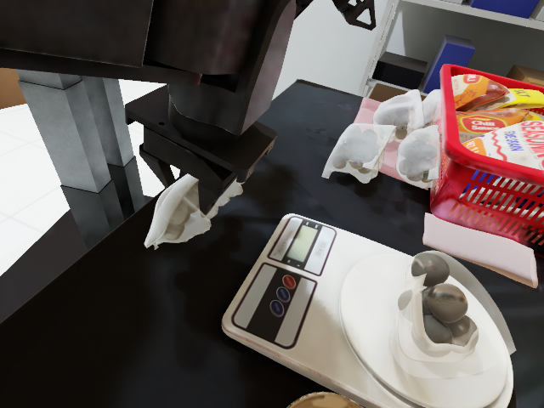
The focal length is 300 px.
From the lens, the filled bag at pixel column 410, row 161 is about 44 cm away.
The camera sees the translucent plastic bag at pixel column 410, row 323 at a depth of 23 cm.
Between the grey ball at pixel column 455, row 308 and the red basket at pixel column 449, row 201, the more distant from the lens is the red basket.
The distance between the camera and the spot at pixel column 382, row 280 comes out to 29 cm.
In camera coordinates, the spot at pixel column 527, row 162 has a depth of 35 cm.
The vector from the red basket at pixel column 449, row 201 to the grey ball at pixel column 455, row 308 has a length of 21 cm.
